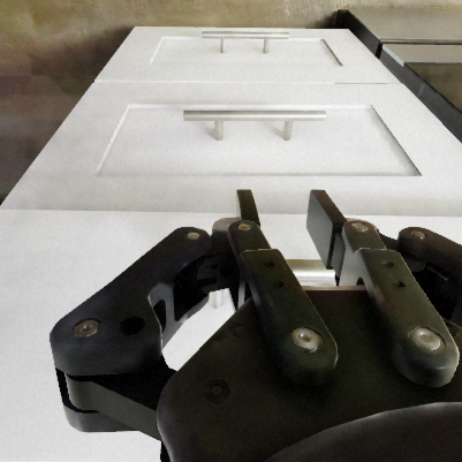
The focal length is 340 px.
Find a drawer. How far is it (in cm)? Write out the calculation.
Location: (256, 50)
Endpoints: (114, 54), (374, 55)
Span in pixels = sqrt((374 - 114)^2 + (55 - 54)^2) = 260 px
Physical span: about 44.6 cm
Depth = focal length * physical span / span in pixels = 340 * 44.6 / 260 = 58.3 cm
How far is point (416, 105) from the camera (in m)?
0.442
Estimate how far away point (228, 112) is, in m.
0.362
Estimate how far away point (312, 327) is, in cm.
7.3
